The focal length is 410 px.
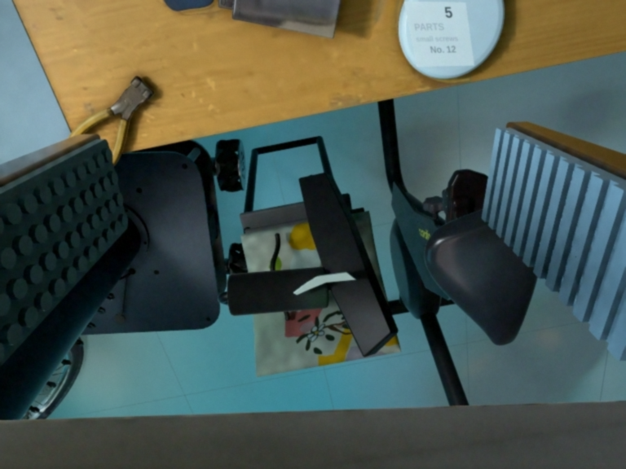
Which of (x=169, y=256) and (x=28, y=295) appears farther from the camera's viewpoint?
(x=169, y=256)

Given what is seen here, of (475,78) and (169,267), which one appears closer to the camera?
(475,78)

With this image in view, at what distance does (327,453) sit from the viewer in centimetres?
2.1

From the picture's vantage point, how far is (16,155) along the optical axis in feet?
1.276

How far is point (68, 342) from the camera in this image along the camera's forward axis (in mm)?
672

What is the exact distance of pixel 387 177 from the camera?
3.948 ft

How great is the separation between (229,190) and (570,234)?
110.7 cm

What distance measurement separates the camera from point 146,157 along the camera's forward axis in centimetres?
92.2

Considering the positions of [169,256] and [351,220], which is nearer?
[351,220]

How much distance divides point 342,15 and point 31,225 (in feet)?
1.151

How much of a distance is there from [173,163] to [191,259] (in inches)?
9.72

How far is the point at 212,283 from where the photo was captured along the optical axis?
1.071 metres

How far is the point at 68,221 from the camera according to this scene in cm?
7.5

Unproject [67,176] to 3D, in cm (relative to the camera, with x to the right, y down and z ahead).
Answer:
(-4.4, -1.1, 7.5)

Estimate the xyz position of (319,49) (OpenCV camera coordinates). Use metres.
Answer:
(0.006, -0.164, 0.365)

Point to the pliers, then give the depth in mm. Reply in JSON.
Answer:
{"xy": [122, 107], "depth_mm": 369}

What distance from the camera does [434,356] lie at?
1031 millimetres

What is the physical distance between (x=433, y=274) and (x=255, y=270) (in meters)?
0.388
